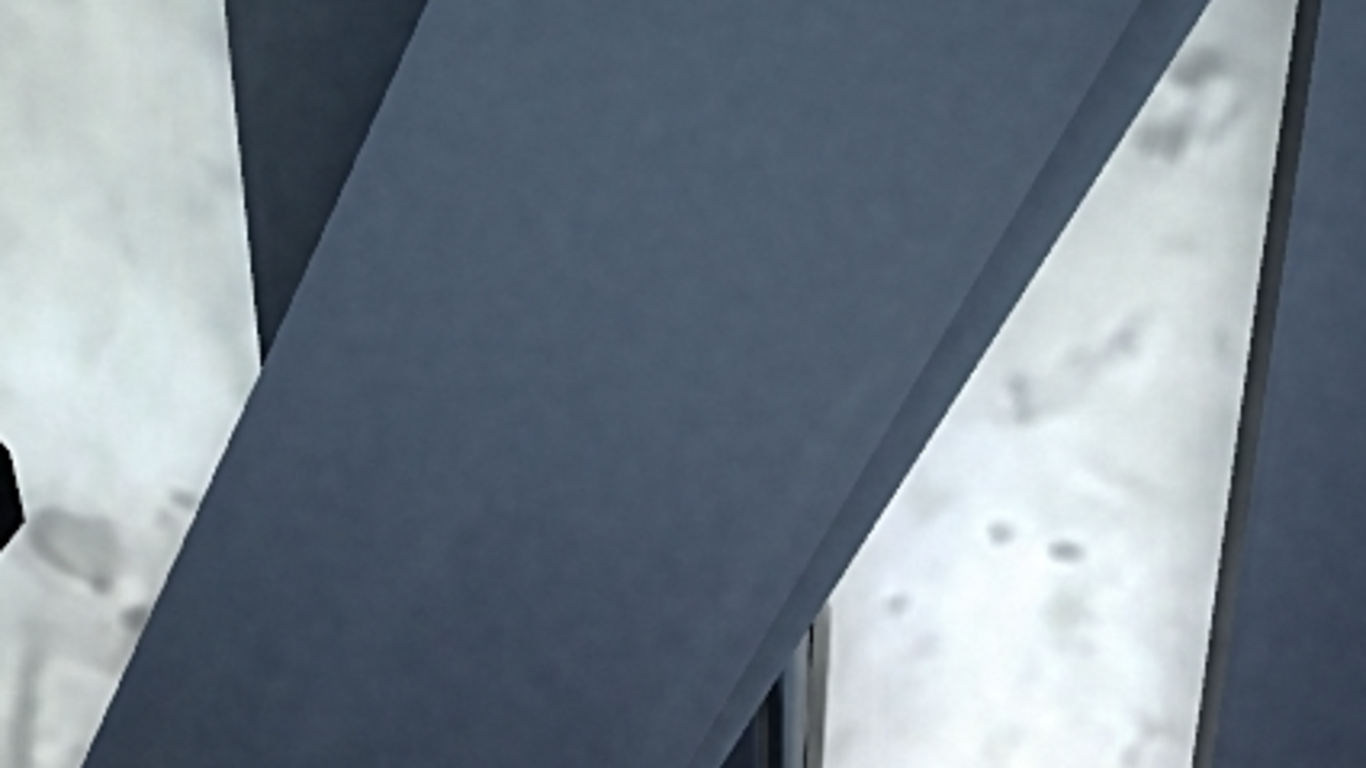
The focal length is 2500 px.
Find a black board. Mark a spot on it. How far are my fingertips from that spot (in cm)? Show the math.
Where the fingertips would meet: pixel (1004, 136), depth ~ 10.8 cm
Black board: pixel (448, 705), depth ~ 22.4 cm
Forward = object depth - fingertip depth = 22.4 - 10.8 = 11.6 cm
Right of the fingertips ~ -5.0 cm
Down from the fingertips ~ 3.0 cm
Distance = sqrt(forward**2 + right**2 + down**2) = sqrt(11.6**2 + (-5.0)**2 + 3.0**2) = 13.0 cm
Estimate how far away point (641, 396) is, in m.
0.209
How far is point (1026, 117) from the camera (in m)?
0.198
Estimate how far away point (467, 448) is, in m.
0.211
